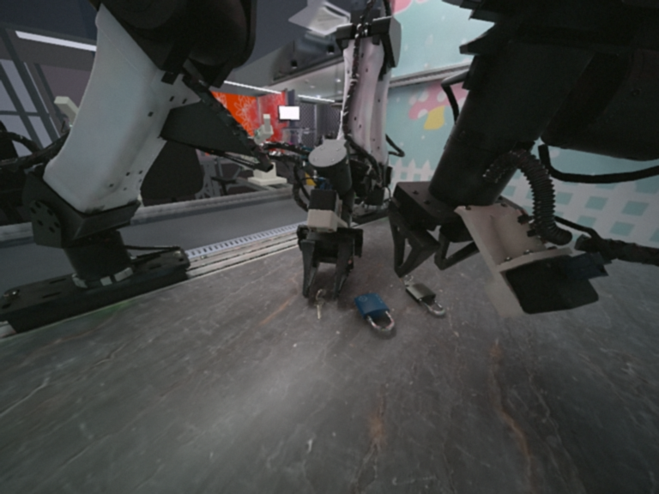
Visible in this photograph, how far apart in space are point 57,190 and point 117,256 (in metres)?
0.106

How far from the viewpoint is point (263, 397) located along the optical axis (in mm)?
201

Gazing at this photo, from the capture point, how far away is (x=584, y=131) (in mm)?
140

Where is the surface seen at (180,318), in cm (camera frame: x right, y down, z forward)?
(-19.4, 9.3, 28.8)

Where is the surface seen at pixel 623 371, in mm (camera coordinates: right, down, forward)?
(302, 128, 227)

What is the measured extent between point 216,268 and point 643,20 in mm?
500

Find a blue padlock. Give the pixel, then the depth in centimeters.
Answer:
[365,303], 29.6 centimeters

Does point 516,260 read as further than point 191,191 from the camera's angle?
No

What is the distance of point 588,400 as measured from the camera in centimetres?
20.2

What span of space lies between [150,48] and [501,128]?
0.811 ft

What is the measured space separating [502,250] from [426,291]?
0.171 metres

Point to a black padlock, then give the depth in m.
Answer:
(420, 290), 0.327 m

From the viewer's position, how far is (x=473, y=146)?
0.529ft

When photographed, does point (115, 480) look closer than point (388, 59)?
Yes

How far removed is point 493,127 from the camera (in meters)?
0.149

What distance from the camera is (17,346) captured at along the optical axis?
0.247m

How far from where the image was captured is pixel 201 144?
0.215 meters

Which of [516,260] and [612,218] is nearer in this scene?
[516,260]

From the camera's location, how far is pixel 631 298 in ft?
1.106
